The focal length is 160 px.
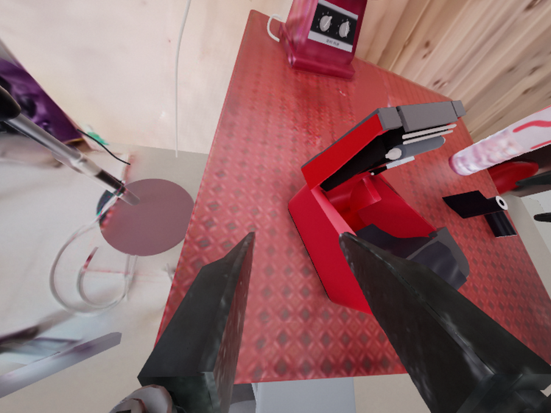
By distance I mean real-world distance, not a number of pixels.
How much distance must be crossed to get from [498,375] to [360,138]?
0.12m

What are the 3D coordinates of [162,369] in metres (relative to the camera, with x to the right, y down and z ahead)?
(-0.019, 0.027, 0.027)

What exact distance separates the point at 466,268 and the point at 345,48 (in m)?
0.48

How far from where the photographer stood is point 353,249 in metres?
0.07

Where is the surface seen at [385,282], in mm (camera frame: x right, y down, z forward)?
(34, 23, 51)

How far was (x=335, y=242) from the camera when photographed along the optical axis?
17.0cm

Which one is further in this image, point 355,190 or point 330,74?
point 330,74

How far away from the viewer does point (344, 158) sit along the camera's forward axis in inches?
5.14

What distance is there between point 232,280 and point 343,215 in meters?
0.23

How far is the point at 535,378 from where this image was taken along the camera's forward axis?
2.7 centimetres

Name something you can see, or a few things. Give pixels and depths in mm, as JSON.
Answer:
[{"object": "black roll", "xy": [478, 205], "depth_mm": 320}, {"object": "plastic water bottle", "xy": [468, 160], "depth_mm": 378}]

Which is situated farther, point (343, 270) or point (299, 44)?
point (299, 44)

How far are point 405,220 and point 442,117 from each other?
0.12 m

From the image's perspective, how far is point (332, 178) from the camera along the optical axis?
0.546ft

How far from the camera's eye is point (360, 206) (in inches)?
9.36

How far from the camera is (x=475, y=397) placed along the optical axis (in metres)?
0.03

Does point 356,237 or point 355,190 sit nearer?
point 356,237

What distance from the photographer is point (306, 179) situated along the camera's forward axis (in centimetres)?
18.2
